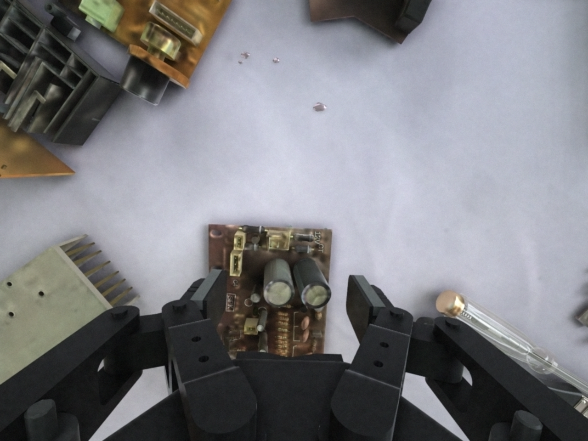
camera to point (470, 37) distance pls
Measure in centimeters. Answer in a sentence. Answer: Point (470, 37) appears at a camera distance of 16.0 cm.
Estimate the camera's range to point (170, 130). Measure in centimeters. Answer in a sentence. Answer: The depth of point (170, 130) is 16.9 cm.
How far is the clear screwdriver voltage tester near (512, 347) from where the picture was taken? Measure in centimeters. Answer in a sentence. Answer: The clear screwdriver voltage tester near (512, 347) has a depth from the camera of 18.0 cm.
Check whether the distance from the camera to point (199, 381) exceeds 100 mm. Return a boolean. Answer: false
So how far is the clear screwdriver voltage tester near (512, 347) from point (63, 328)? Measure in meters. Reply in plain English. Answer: Straight-line distance, the clear screwdriver voltage tester near (512, 347) to point (63, 328): 0.271 m.
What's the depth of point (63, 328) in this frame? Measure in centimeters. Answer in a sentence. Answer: Point (63, 328) sits 16.4 cm from the camera.
